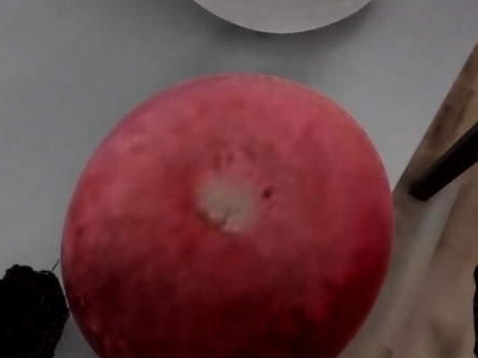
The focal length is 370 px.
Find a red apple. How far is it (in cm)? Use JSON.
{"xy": [212, 237], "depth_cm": 6.6}
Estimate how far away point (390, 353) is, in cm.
75.5
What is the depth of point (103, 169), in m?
0.07
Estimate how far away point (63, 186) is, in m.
0.13
